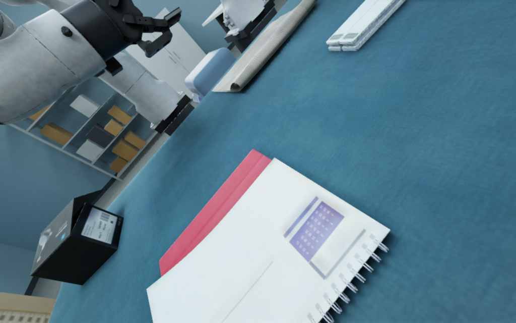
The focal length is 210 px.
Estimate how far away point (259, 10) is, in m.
0.781
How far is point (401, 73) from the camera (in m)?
0.228
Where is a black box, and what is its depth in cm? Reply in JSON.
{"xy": [78, 245], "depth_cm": 38.1}
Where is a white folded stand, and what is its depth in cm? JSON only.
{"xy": [355, 29], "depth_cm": 30.5}
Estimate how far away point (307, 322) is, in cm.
14.0
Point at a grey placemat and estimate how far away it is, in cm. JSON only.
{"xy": [287, 25], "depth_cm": 48.7}
